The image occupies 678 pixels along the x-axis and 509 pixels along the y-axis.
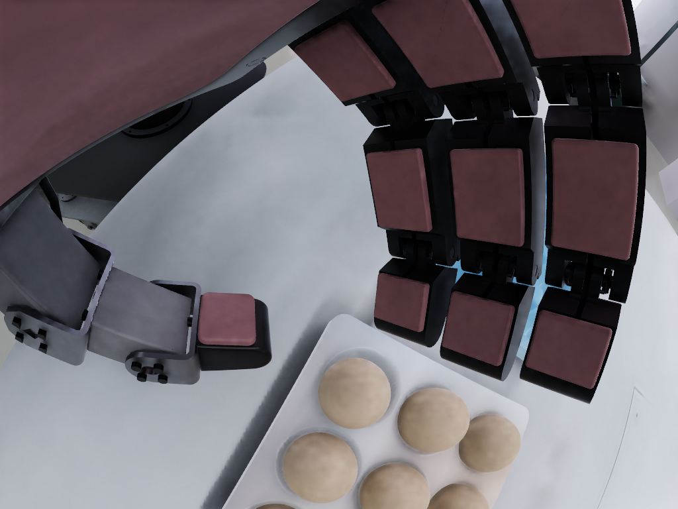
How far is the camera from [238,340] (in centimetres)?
10.0

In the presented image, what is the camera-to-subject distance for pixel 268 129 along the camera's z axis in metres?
0.260

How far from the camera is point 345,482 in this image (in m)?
0.129

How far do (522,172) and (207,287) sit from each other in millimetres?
194

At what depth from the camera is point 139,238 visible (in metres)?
0.202

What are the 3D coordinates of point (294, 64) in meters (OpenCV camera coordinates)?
(-0.048, -0.209, 0.302)

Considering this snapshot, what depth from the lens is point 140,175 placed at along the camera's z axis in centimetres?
56.4

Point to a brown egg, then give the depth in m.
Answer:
(334, 468), 0.129 m

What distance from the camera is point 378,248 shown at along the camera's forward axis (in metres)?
0.241

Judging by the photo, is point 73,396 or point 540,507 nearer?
point 73,396

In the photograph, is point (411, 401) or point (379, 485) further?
point (411, 401)

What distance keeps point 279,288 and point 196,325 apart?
11.1 centimetres

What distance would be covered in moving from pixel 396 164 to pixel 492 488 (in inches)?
8.77

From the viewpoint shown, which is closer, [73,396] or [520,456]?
[73,396]

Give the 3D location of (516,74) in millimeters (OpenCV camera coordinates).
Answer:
(45, -46, 63)

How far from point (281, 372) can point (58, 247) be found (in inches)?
5.96

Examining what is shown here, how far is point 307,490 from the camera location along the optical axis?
0.124 m

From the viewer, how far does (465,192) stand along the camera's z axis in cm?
9.2
